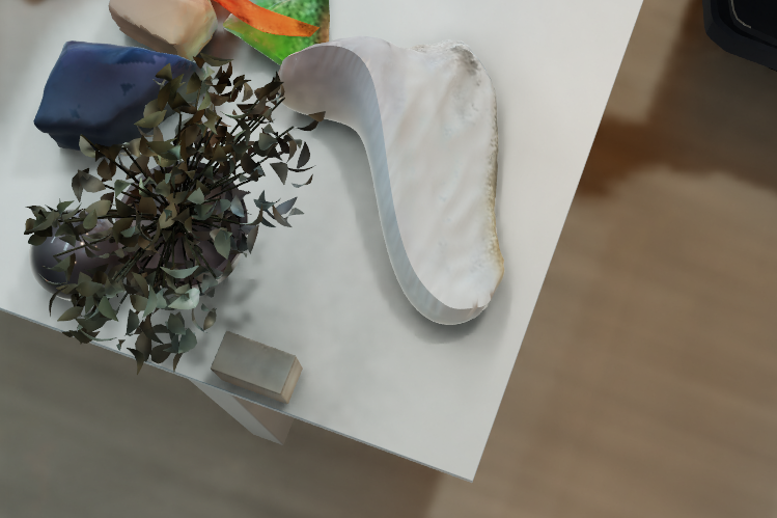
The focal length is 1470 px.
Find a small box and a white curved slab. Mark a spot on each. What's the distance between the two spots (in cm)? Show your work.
Small box: at (252, 355), depth ≈ 142.5 cm
White curved slab: at (435, 150), depth ≈ 151.5 cm
Difference in the image plane ≈ 26.1 cm
Depth difference = 151.5 - 142.5 = 9.0 cm
Distance = sqrt(difference in the image plane^2 + depth difference^2) = sqrt(26.1^2 + 9.0^2) = 27.6 cm
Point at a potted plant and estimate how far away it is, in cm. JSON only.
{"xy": [189, 254], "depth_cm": 134.7}
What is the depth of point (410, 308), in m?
1.53
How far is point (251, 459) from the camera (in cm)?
219.8
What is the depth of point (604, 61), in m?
1.63
